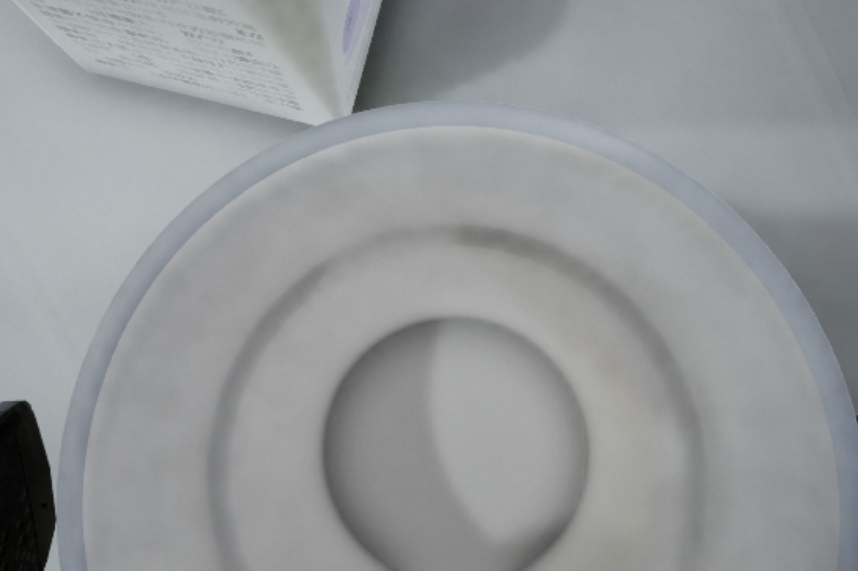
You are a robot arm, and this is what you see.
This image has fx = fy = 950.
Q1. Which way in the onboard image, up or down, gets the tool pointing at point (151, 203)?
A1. up

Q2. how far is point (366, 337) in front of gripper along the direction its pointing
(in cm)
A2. 3.7

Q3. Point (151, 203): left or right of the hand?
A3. left

